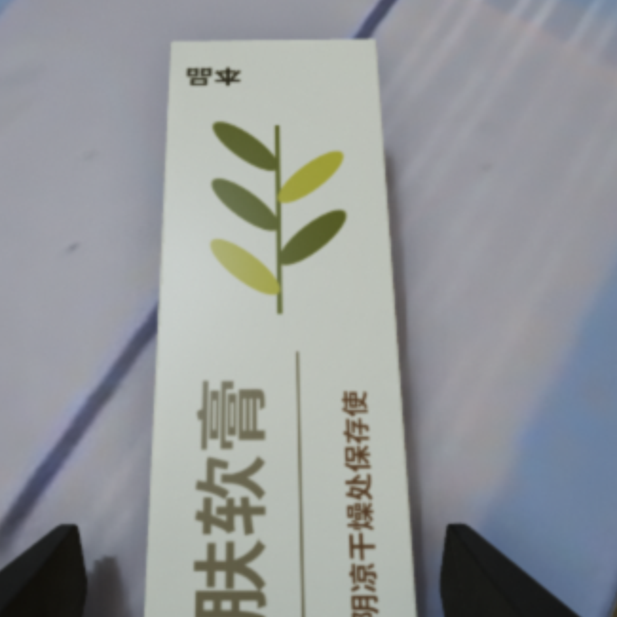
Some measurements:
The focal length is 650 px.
1. Does the extended centerline of the gripper come within 2 centimetres of point (x=325, y=310)?
(A) Yes (B) No
(B) No
2. Give the lateral move that would center the gripper on the long white ointment carton at (x=299, y=321).
Right: 0.6 centimetres.
3. Point (x=168, y=236) within 12 centimetres of the fingers' ends?
(A) No (B) Yes
(B) Yes
4. Using the camera on the wrist, should the hand be nudged up or down to point right at the long white ointment carton at (x=299, y=321)?
(A) up (B) down
(A) up
